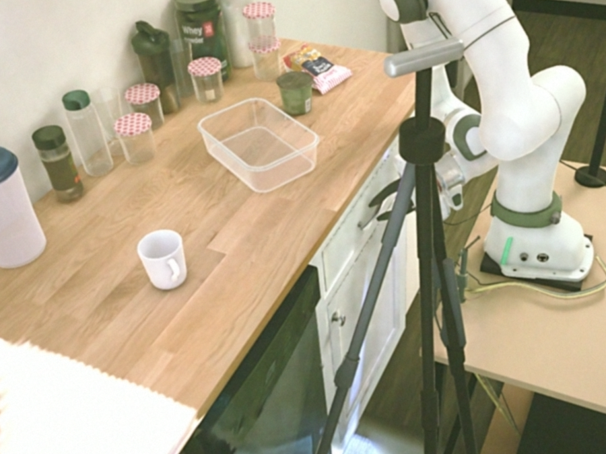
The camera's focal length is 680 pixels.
290 cm: is the clear plastic container at column 269, row 147 farther than that from the camera?
Answer: no
Please identify which of pixel column 429, row 242 and the white translucent jug at column 18, row 238 is nearest the camera. Answer in a sentence.
Answer: Pixel column 429, row 242 is closer.
Which one is farther, camera-wise: the white mug at column 152, row 253 or the chip bag at column 325, row 74? Tell me briefly.
Answer: The chip bag, I'd say.
The chip bag at column 325, row 74 to the white translucent jug at column 18, row 238, how far in centimetres? Tell me briefly.
Answer: 89 cm or so.
Now find how far the clear plastic container at column 269, row 147 is from the white mug at column 152, row 253. I need it in centimetres. Tell me briefly.
Answer: About 45 cm apart.
Using depth, how far is the green cup at column 296, row 106 from pixel column 429, row 242 in centimetres? Answer in a sentence.
Answer: The distance is about 73 cm.
